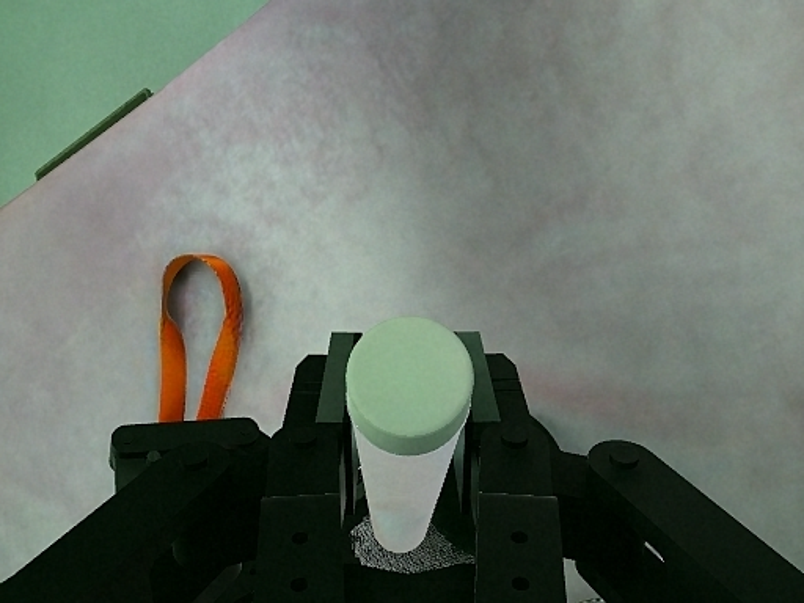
Projected onto the approach axis, the distance from the fingertips to the orange lanyard located at column 231, row 296 comes to 296 millimetres.
Relative to the jaws, the side-to-side position of the orange lanyard located at column 231, row 296 is 101 millimetres left.
